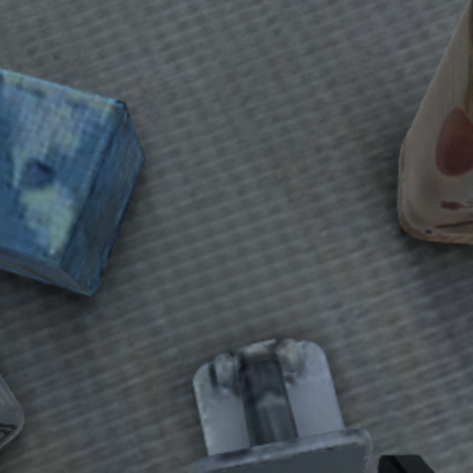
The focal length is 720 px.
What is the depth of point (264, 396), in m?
0.316
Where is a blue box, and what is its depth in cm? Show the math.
Position in the image: (54, 149)
Endpoints: (1, 270), (69, 87)
Span in the image = √((69 − 1)² + (270 − 87)²) = 195 px
Actual span ≈ 9.6 cm
Distance = focal length × actual span ÷ span in the image = 720 × 9.6 ÷ 195 = 35.4 cm
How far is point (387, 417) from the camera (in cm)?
34.9
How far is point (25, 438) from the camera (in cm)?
35.9
